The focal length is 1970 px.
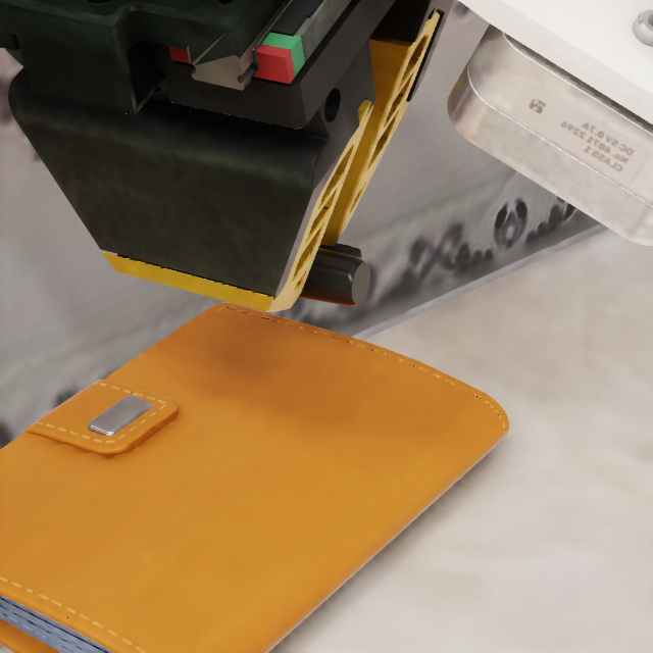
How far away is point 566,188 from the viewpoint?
0.302 meters

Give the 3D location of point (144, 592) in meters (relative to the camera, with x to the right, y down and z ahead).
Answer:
(-0.032, 0.047, 0.348)

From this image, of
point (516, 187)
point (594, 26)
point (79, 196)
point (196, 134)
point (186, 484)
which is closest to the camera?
point (594, 26)

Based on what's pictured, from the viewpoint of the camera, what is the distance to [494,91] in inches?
11.61

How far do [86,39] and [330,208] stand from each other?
7.5cm

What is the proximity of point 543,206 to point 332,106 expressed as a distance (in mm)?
266

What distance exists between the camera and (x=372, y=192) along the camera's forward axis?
1.740ft

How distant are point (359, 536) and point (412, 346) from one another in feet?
0.283

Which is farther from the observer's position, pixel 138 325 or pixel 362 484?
pixel 138 325

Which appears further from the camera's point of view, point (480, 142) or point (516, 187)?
point (516, 187)

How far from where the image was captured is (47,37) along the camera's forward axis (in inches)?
11.77

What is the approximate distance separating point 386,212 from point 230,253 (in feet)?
0.646

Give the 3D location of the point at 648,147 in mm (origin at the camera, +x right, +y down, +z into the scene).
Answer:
(47, -26, 289)

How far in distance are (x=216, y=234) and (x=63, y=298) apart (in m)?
0.138

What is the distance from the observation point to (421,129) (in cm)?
53.3

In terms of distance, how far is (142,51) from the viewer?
305 mm

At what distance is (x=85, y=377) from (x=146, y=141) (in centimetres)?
16.4

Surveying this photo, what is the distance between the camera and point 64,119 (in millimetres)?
339

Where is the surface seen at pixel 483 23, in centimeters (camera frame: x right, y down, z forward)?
(4.2, -8.2, 53.2)

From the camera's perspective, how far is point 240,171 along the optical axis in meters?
0.327

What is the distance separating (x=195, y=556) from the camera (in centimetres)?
35.7

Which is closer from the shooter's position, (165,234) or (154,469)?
(165,234)

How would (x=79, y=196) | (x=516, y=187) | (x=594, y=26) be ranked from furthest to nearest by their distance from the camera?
1. (x=516, y=187)
2. (x=79, y=196)
3. (x=594, y=26)
